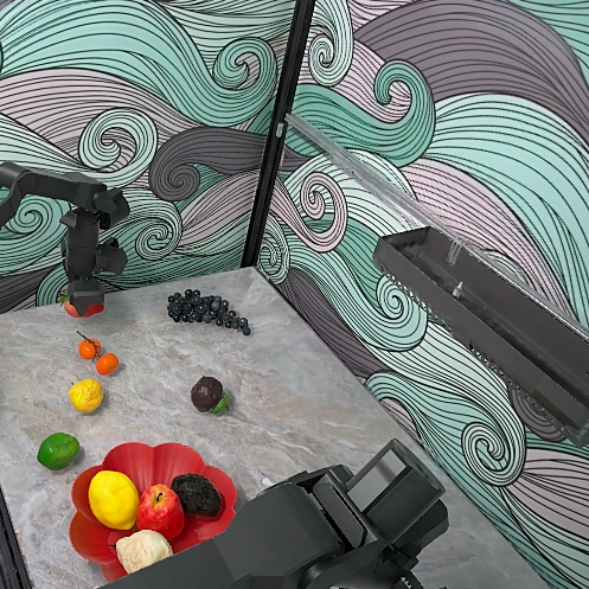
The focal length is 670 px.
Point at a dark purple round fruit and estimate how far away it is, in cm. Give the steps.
Position in the image: (213, 398)
Endpoints: (207, 377), (211, 413)
Apparent span = √((211 - 207)² + (413 - 377)²) = 36 px
Physical span ≈ 6.7 cm
Distance = focal length × physical span / apparent span = 670 × 6.7 / 36 = 124.7 cm
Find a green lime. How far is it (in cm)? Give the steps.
Position in the image: (52, 453)
Endpoints: (45, 438), (71, 463)
Apparent span = √((71 - 45)² + (463 - 438)²) = 36 px
Physical span ≈ 5.7 cm
Distance = focal length × physical span / apparent span = 670 × 5.7 / 36 = 106.1 cm
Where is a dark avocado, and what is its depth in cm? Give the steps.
Position in the image: (202, 495)
Endpoints: (185, 474), (209, 517)
Apparent span = √((209 - 185)² + (517 - 474)²) = 49 px
Physical span ≈ 7.1 cm
Distance = focal length × physical span / apparent span = 670 × 7.1 / 49 = 97.1 cm
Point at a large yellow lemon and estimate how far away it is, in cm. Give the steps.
Position in the image: (114, 507)
Endpoints: (89, 494), (138, 504)
Apparent span = √((138 - 89)² + (504 - 494)²) = 50 px
Physical span ≈ 7.3 cm
Distance = focal length × physical span / apparent span = 670 × 7.3 / 50 = 97.8 cm
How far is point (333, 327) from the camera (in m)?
1.438
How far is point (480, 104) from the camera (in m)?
1.033
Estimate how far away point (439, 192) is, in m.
1.134
